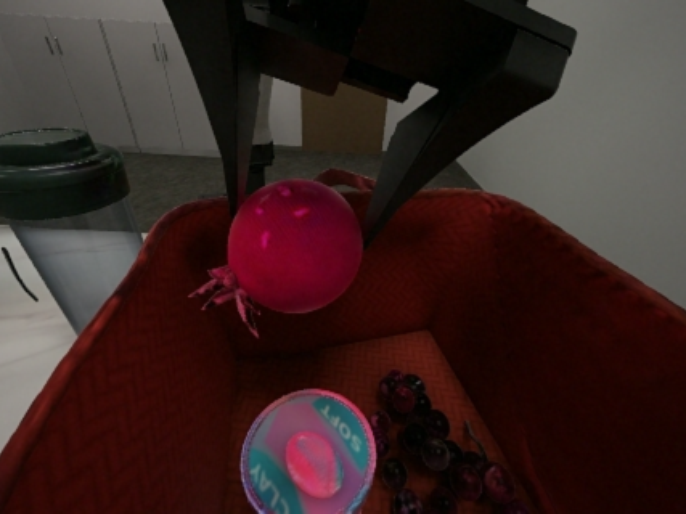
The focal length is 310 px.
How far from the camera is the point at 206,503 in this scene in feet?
0.569

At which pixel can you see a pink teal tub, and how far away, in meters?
[304, 476], 0.147 meters

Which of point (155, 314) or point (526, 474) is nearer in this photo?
point (155, 314)

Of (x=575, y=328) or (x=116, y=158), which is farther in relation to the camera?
(x=116, y=158)

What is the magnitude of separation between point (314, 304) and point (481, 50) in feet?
0.403

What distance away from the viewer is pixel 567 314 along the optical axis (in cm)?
19.5

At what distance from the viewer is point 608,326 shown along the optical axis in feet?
0.569

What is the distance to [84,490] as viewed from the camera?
0.099m

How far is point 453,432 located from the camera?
25.9 cm

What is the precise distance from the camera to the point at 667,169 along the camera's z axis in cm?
115.6

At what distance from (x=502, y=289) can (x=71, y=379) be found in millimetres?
257

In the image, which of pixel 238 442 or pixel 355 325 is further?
pixel 355 325

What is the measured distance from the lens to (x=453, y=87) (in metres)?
0.120

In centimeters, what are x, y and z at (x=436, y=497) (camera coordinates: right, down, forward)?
(6.1, 15.8, 20.6)

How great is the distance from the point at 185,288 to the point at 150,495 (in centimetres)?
11.6

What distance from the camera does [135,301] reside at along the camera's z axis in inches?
5.86

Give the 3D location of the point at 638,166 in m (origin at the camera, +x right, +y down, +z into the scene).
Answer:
(1.197, -0.367, 1.272)

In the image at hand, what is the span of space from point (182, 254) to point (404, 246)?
0.184m

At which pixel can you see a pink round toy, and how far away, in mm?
(283, 235), 143 mm
